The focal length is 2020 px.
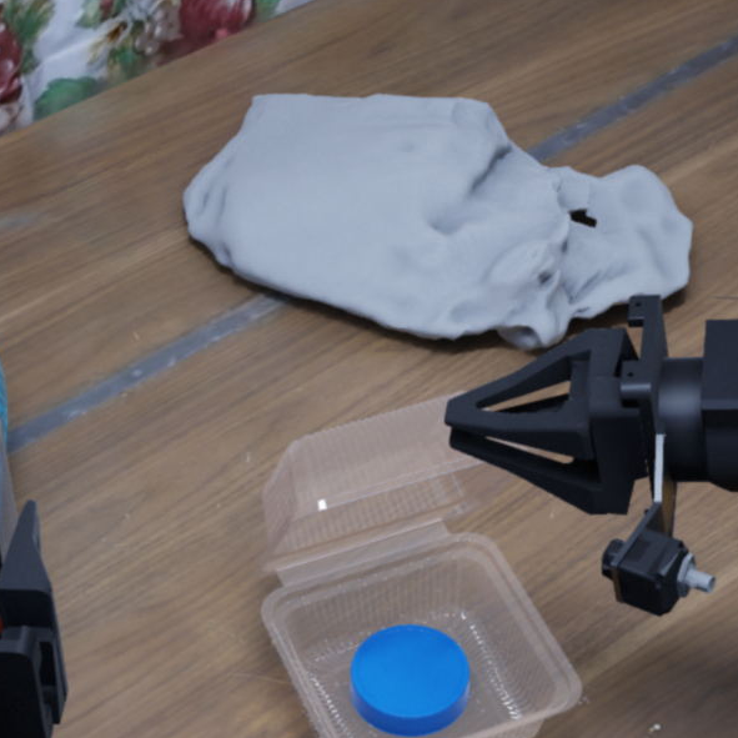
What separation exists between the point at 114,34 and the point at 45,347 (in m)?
0.316

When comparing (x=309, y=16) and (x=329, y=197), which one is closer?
(x=329, y=197)

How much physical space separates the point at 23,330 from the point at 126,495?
0.167 m

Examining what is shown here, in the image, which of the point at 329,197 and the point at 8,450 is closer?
the point at 8,450

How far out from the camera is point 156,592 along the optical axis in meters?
1.137

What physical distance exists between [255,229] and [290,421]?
0.482 ft

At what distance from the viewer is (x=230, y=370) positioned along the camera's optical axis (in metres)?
1.274

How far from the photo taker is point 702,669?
1096mm

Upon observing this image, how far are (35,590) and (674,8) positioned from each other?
3.211 ft

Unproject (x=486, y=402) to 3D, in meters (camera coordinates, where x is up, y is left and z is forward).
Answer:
(-0.016, -0.054, 0.937)

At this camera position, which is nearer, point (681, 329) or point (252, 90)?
point (681, 329)

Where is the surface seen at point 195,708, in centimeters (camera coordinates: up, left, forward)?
(-18.0, 9.2, 107.7)

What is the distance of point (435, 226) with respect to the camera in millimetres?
1307

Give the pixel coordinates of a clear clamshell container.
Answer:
[331,560]

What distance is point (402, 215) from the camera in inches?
51.28

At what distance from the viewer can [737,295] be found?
1329 millimetres

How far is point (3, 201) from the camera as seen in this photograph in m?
1.400

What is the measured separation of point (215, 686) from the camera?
108.8 centimetres
